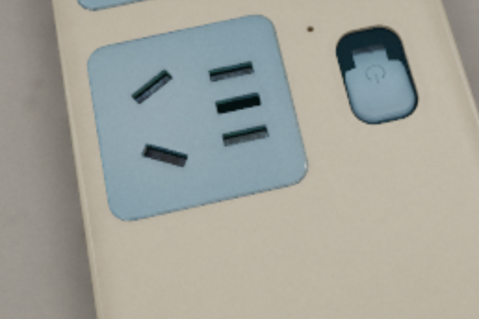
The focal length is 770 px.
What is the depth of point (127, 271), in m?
0.125
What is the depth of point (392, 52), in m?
0.137
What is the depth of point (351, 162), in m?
0.129
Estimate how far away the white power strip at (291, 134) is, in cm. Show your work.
Actual size ≈ 6.9 cm
Edge pixels: (76, 165), (477, 108)
Apparent size = √((477 − 76)² + (165 − 108)²) = 405 px
Distance from the camera = focal length × actual size ÷ apparent size = 770 × 6.9 ÷ 405 = 13.1 cm
